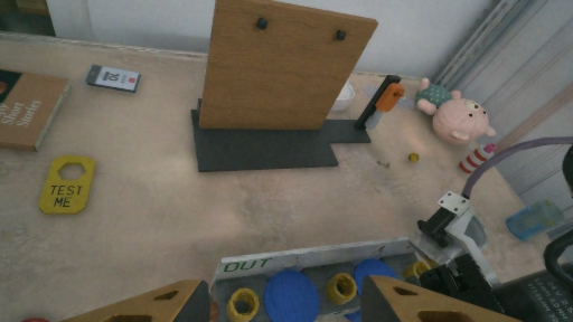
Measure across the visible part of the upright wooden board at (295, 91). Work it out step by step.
Physical span: about 25.8 cm
Edges: (295, 4), (295, 168)
Span in the image = 168 - 4 = 164 px
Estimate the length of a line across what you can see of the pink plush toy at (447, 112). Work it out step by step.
Physical span: about 17.6 cm
Edges: (416, 91), (481, 136)
Span in the image = sqrt((481 - 416)^2 + (136 - 91)^2) = 79 px
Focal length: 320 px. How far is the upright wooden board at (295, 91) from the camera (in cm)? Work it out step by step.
Depth = focal length * physical span / span in the image = 320 * 25.8 / 164 = 50.3 cm
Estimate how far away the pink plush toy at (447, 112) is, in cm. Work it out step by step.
Depth = focal length * physical span / span in the image = 320 * 17.6 / 79 = 71.3 cm
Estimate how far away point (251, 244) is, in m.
0.442
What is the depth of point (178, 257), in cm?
40.2
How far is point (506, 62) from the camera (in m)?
0.786
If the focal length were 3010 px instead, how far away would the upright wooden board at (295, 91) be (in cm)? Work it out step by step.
Depth = focal length * physical span / span in the image = 3010 * 25.8 / 164 = 473.5 cm
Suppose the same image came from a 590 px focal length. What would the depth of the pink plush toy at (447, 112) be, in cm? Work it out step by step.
Depth = focal length * physical span / span in the image = 590 * 17.6 / 79 = 131.4 cm
